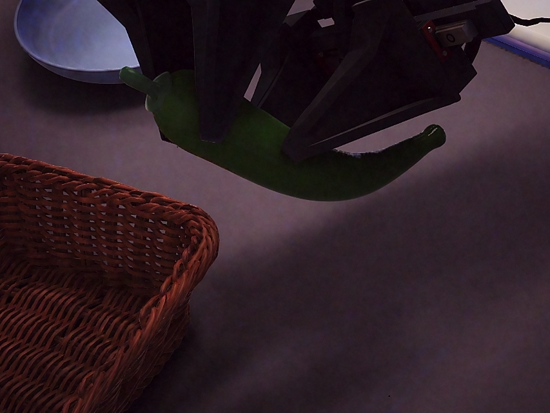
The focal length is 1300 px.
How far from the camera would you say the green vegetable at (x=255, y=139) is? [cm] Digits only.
57.7

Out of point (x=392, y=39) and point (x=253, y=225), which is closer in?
point (x=392, y=39)

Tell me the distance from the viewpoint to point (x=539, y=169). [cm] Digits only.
77.0

